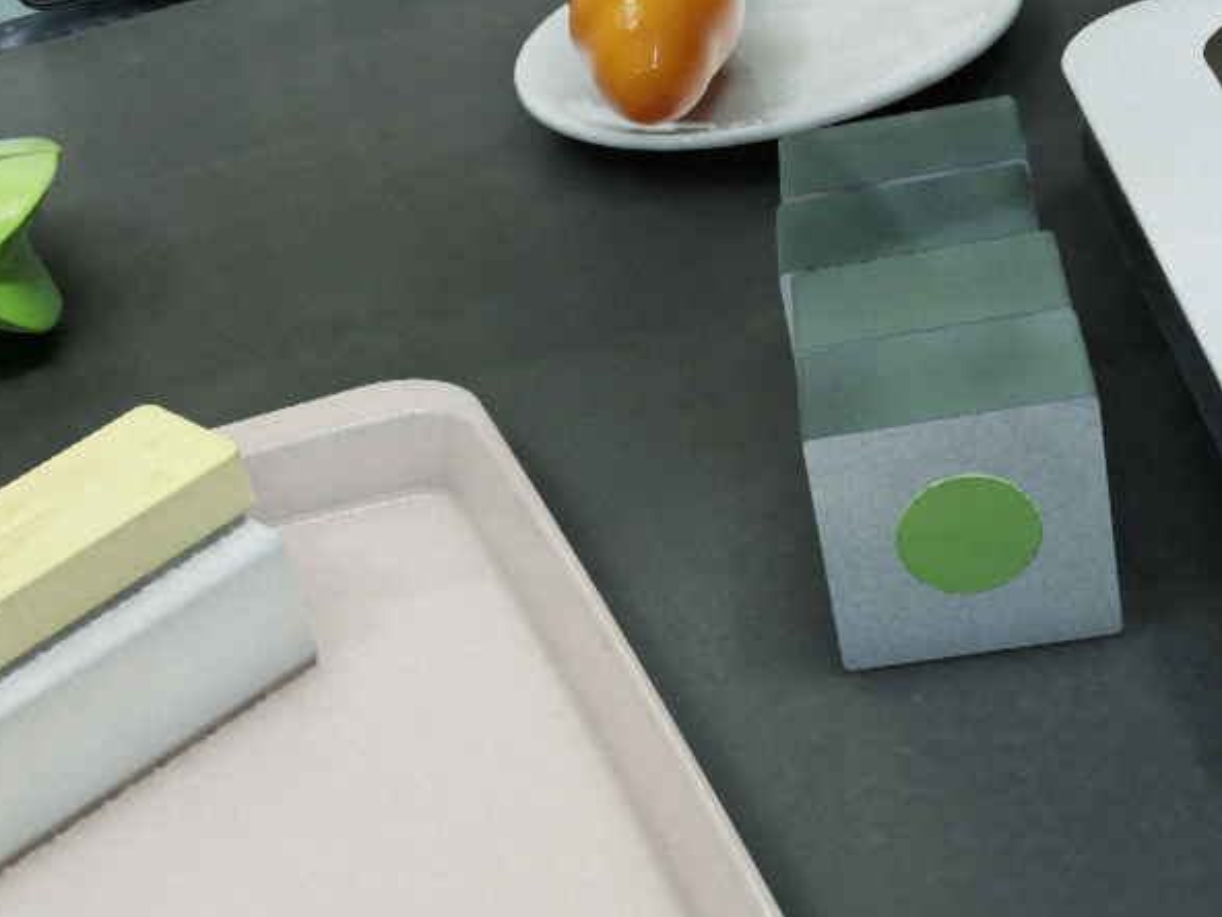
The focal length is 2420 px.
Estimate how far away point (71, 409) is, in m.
0.436
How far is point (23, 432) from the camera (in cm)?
43.3
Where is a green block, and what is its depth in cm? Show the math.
Position in the image: (923, 300)
Opposite edges: (792, 315), (1062, 268)
Size in the image = sqrt((1062 - 792)^2 + (315 - 268)^2) = 274 px
Real size: about 3.6 cm
Depth = focal length * real size / size in the image = 2420 * 3.6 / 274 = 31.8 cm
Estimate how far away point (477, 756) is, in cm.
32.2
